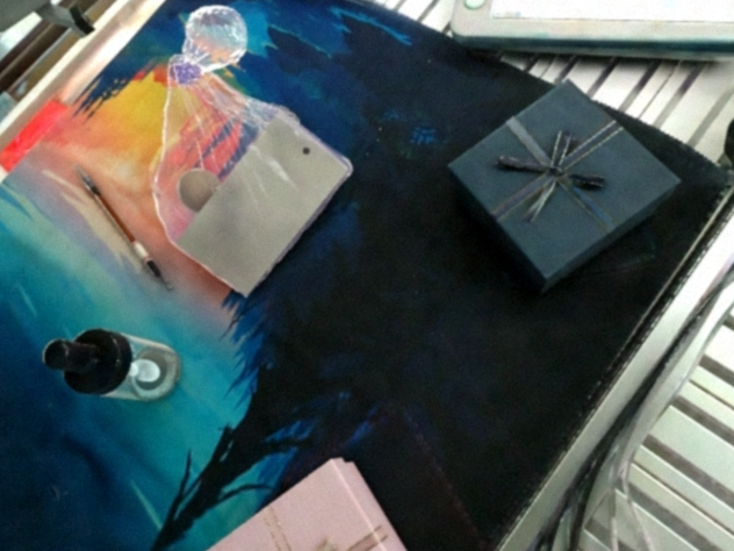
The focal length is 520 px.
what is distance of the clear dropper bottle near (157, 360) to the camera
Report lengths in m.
~0.56 m

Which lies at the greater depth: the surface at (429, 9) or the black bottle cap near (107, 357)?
The surface at (429, 9)

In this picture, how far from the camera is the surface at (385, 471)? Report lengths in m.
~0.52 m

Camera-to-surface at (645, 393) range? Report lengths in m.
~0.41 m

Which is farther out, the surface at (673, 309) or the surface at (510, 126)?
The surface at (510, 126)

